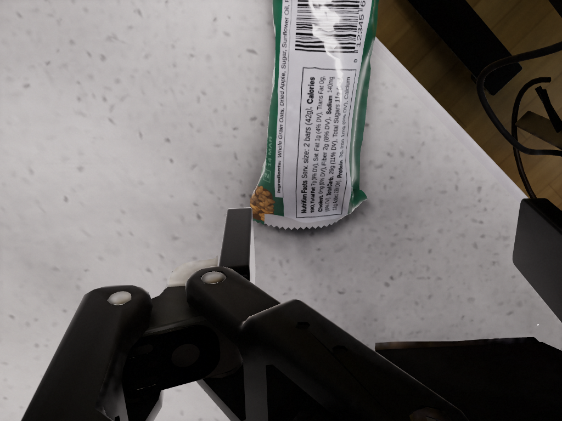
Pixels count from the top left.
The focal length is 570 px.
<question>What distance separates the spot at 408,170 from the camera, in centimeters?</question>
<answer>26.6 centimeters.</answer>
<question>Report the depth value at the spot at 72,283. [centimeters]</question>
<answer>27.8 centimeters.</answer>
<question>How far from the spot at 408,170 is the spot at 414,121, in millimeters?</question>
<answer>23 millimeters.</answer>
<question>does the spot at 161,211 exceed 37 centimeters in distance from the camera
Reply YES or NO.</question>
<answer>NO.</answer>
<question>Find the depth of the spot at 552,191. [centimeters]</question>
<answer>122.6 centimeters.</answer>
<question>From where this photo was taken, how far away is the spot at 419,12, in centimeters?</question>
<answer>99.2 centimeters.</answer>
